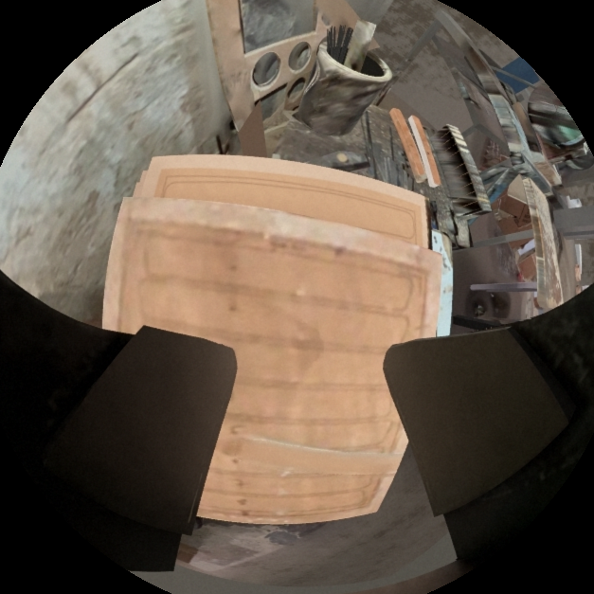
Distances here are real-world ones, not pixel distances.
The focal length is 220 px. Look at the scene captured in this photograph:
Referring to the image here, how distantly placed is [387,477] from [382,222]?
20.4cm

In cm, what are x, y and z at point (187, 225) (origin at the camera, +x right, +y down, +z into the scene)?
(-6.1, -4.0, 10.9)

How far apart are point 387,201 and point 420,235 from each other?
3.6cm

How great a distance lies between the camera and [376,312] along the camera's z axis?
127 mm

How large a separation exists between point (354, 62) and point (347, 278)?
33.8 cm

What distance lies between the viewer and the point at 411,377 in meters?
0.059

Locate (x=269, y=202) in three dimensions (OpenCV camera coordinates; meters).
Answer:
(-0.017, -0.059, 0.131)

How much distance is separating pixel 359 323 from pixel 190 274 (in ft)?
0.321

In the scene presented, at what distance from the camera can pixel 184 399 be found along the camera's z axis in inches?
1.69

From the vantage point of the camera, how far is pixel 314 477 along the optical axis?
0.402 feet

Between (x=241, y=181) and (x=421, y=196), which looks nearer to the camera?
(x=241, y=181)

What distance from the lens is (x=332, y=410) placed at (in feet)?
0.405

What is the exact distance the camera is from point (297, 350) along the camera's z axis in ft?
0.393

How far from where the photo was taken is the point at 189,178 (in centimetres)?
12.2

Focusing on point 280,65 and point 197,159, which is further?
point 280,65

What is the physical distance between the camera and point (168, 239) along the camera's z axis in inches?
4.23

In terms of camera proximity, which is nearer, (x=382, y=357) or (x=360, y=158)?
(x=382, y=357)
